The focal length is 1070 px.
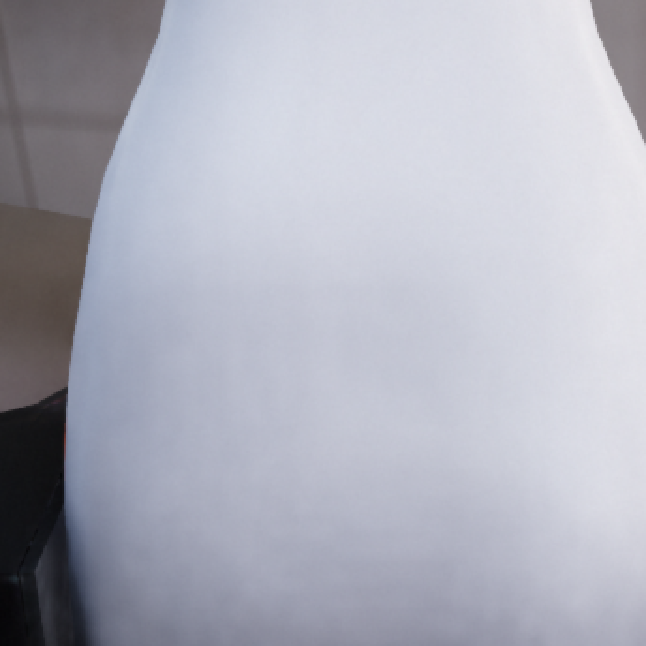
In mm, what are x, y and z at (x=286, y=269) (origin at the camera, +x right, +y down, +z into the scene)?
(-3, -4, 78)

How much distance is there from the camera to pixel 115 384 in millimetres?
81

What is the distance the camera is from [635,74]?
1.738 feet

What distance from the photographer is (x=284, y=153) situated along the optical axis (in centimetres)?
8.1

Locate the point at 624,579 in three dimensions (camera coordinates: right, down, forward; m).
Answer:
(0.022, 0.019, 0.077)

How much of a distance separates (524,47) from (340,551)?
4.2cm

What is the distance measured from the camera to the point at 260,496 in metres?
0.075

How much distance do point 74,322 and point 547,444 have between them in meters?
0.594

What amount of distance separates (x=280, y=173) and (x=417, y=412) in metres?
0.021

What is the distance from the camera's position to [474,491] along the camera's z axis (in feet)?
0.245

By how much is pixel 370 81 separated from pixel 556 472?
0.033 meters

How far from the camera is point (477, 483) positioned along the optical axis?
0.245ft

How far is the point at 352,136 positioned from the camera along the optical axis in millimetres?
81

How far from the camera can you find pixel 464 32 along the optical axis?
8.3 centimetres

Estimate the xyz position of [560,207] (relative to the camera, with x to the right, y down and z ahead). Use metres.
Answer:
(0.018, -0.009, 0.080)

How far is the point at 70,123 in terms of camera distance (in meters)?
0.880
